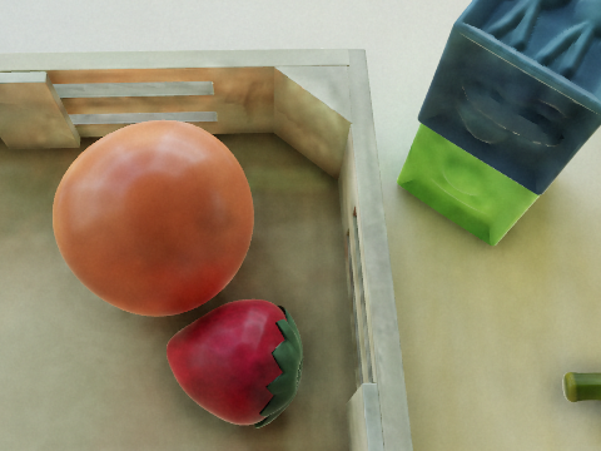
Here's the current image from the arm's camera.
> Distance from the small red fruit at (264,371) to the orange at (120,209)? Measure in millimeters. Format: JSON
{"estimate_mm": 72}
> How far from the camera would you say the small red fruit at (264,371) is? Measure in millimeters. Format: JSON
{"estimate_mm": 222}
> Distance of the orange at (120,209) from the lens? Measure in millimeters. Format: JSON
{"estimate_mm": 209}
